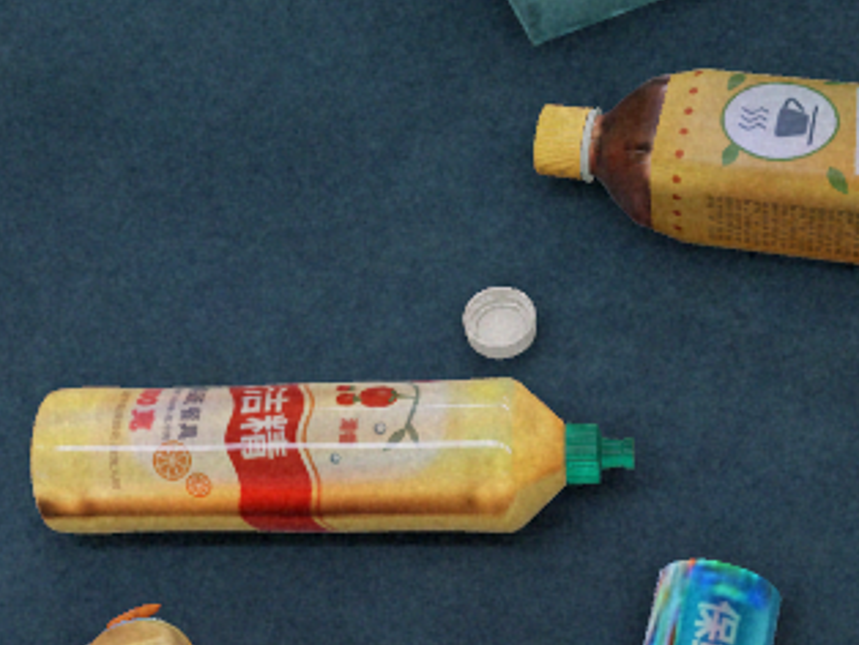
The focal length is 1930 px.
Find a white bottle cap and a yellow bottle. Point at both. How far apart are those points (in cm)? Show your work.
White bottle cap: pixel (504, 310), depth ≈ 81.2 cm
Yellow bottle: pixel (94, 446), depth ≈ 74.9 cm
Gap in the image plane ≈ 17.5 cm
Depth gap = 81.2 − 74.9 = 6.3 cm
Distance = √(gap in the image plane² + depth gap²) = √(17.5² + 6.3²) = 18.6 cm
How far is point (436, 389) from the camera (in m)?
0.736
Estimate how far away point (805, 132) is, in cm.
76.1
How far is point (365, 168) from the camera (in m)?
0.871
